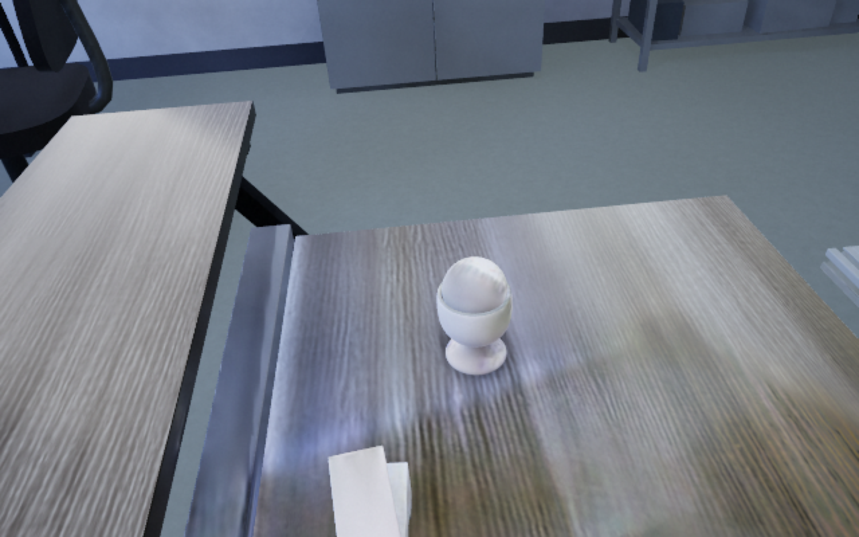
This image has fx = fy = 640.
Can I get the width of the egg @ (470, 277)?
Answer:
4.0 centimetres
How far away does the egg cup @ (470, 341) sit from the point where this was shot?
Answer:
40.5 centimetres
Which is at a greater distance from the camera, the flat block @ (363, 509) or the egg @ (470, 277)?
Answer:
the egg
